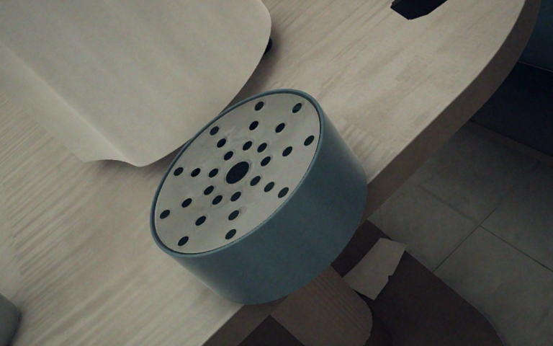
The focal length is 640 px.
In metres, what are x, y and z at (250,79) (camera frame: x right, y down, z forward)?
(-0.021, -0.076, 0.519)

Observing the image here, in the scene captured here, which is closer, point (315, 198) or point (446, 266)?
point (315, 198)

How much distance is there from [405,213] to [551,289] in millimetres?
363

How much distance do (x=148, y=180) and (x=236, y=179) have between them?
0.11 metres

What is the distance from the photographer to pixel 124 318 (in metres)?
0.41

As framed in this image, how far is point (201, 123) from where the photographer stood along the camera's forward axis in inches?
18.63

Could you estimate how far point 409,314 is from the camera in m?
1.18

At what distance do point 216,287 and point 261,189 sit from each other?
60mm

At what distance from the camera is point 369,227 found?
1.38m

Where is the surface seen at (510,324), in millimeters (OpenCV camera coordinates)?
(389, 252, 1063)

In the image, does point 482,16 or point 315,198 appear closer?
point 315,198

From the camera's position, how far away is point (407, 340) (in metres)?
1.15

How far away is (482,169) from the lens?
4.311ft

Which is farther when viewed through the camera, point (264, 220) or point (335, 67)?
point (335, 67)

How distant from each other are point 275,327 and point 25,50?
1.03 m

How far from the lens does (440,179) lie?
1362 mm

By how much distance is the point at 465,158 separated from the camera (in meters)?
1.36
